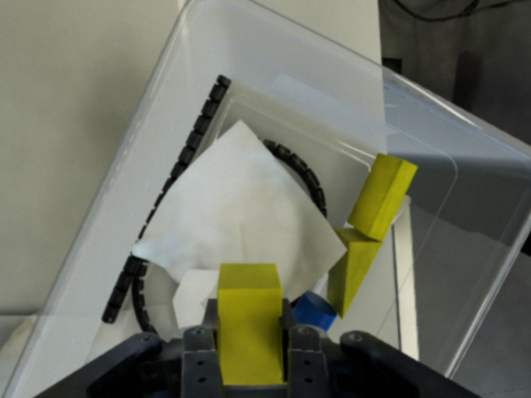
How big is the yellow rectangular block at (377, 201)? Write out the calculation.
Real span ~ 5.9 cm
Endpoints: (363, 233), (398, 158)
Span in the image = sqrt((398 - 363)**2 + (233 - 158)**2) = 83 px
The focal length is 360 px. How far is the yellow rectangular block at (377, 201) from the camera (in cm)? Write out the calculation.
Distance = focal length * real span / span in the image = 360 * 5.9 / 83 = 25.6 cm
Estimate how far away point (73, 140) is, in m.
0.28
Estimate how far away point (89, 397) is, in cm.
10.4
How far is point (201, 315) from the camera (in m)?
0.29
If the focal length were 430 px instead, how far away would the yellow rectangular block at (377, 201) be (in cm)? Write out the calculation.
Distance = focal length * real span / span in the image = 430 * 5.9 / 83 = 30.6 cm
